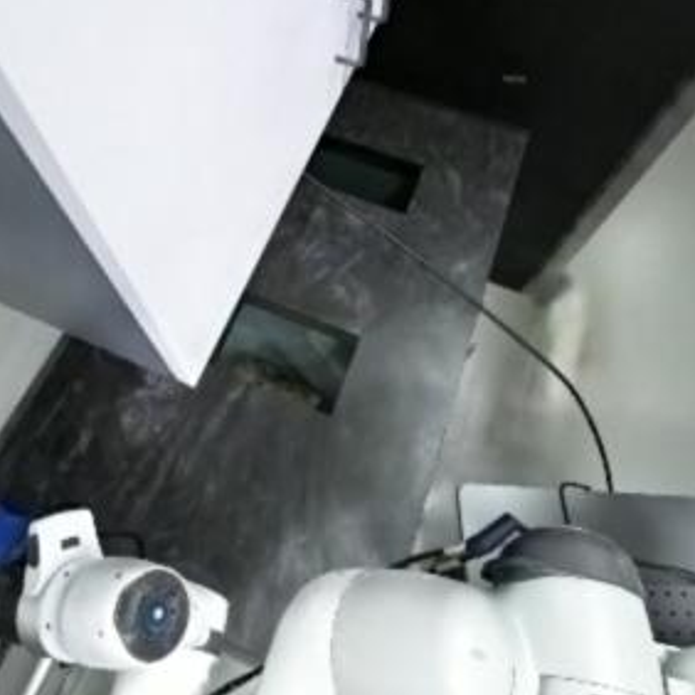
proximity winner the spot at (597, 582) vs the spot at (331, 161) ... The spot at (597, 582)
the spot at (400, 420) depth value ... 108.5 cm
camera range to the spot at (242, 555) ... 101.4 cm
